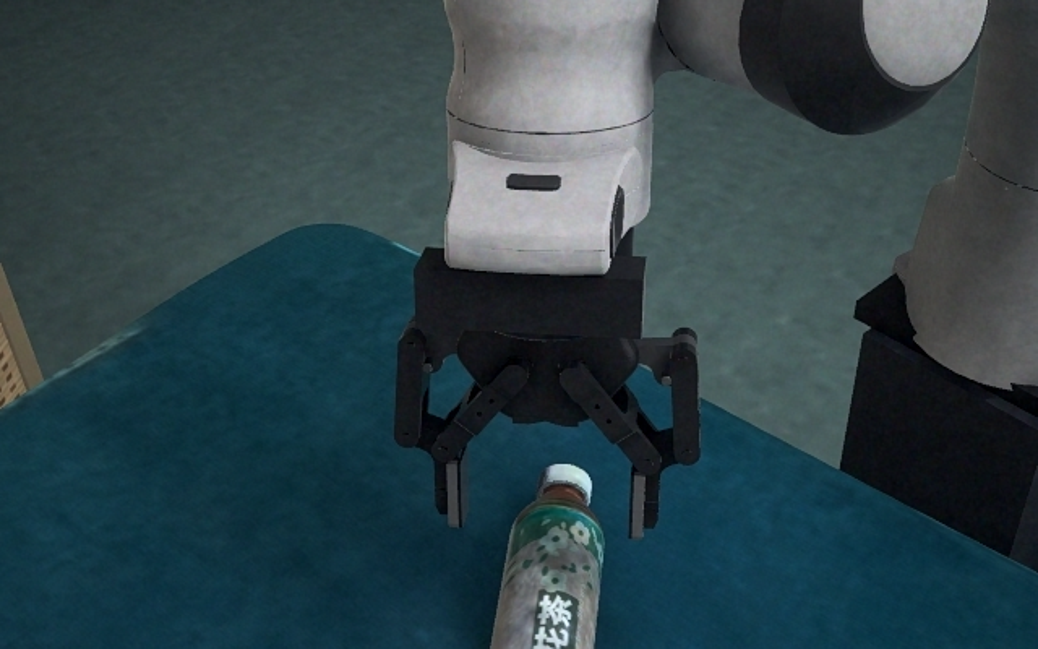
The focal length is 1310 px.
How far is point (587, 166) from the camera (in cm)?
52.2
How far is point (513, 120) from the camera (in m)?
0.52
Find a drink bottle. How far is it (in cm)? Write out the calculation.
Location: (552, 586)
Opposite edges: (504, 563), (601, 573)
Apparent span = sqrt((601 - 504)^2 + (573 - 563)^2) = 98 px
Physical span: about 5.2 cm
Depth = focal length * physical span / apparent span = 1310 * 5.2 / 98 = 69.5 cm
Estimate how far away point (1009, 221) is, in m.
0.80
